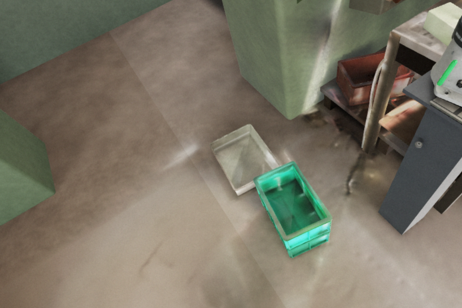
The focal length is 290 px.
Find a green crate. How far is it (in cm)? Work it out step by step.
Position in the image: (284, 200)
Edge pixels: (276, 168), (312, 239)
Size in the image = sqrt((312 - 276)^2 + (239 - 168)^2) = 80 px
True size: about 32.6 cm
Depth = focal length * true size / size in the image = 290 * 32.6 / 80 = 118.2 cm
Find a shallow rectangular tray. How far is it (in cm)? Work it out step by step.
Position in the image: (251, 156)
Edge pixels: (223, 170), (266, 145)
Size in the image = sqrt((266 - 223)^2 + (170 - 145)^2) = 50 px
True size: about 28.3 cm
Depth = focal length * true size / size in the image = 290 * 28.3 / 50 = 164.1 cm
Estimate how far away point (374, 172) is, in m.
1.456
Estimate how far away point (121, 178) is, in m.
1.713
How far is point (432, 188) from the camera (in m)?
0.911
